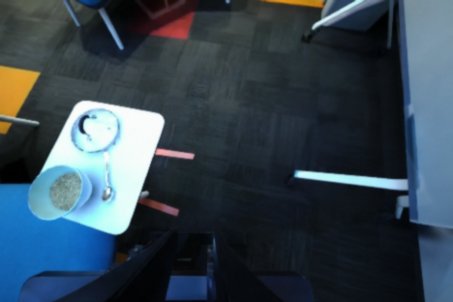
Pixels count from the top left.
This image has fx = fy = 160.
In the photo, the point at 173,292 is found to the left of the gripper.
From the fingertips, the distance to the point at 283,291 comes to 0.338 m.
The approach depth from the fingertips to the point at 173,292 is about 0.052 m.
The separation between the fingertips and the point at 186,283 measures 0.301 m.
